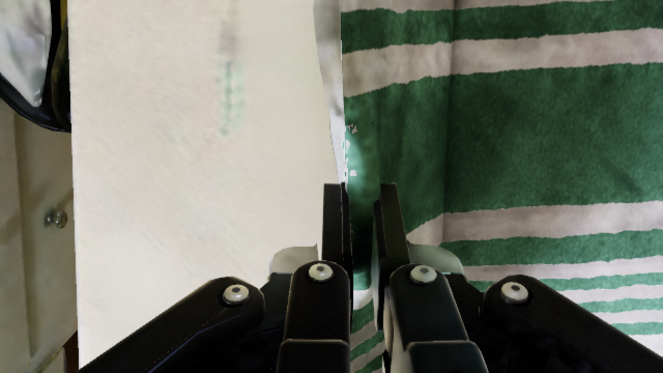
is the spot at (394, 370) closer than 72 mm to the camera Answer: No.
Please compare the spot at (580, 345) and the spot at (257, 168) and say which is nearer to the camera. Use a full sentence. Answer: Between the spot at (580, 345) and the spot at (257, 168), the one more in the foreground is the spot at (580, 345).
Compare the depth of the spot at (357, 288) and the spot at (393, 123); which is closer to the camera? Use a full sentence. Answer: In this photo, of the spot at (357, 288) and the spot at (393, 123), the one closer to the camera is the spot at (357, 288).
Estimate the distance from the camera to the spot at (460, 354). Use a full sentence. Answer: The distance from the camera to the spot at (460, 354) comes out to 94 mm.
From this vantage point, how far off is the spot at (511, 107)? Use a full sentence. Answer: The camera sees the spot at (511, 107) at a depth of 226 mm.
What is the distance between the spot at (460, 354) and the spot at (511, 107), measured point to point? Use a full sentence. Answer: The real-world distance between the spot at (460, 354) and the spot at (511, 107) is approximately 152 mm.
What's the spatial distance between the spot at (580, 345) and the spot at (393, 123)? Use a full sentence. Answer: The spot at (580, 345) and the spot at (393, 123) are 101 mm apart.
